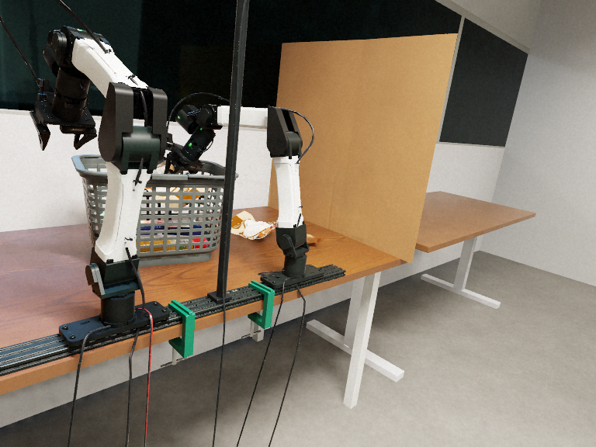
* **the grey plastic basket located at [146, 260] ↔ the surface at [295, 339] distance:** 1298 millimetres
* **the grey plastic basket located at [146, 260] camera distance:** 1170 millimetres
* **the surface at [132, 323] distance to camera:** 811 millimetres
* **extra depth of the surface at [291, 444] over the surface at [185, 302]:** 594 millimetres
* **range delta the surface at [351, 318] minus the surface at [112, 312]:** 1382 millimetres
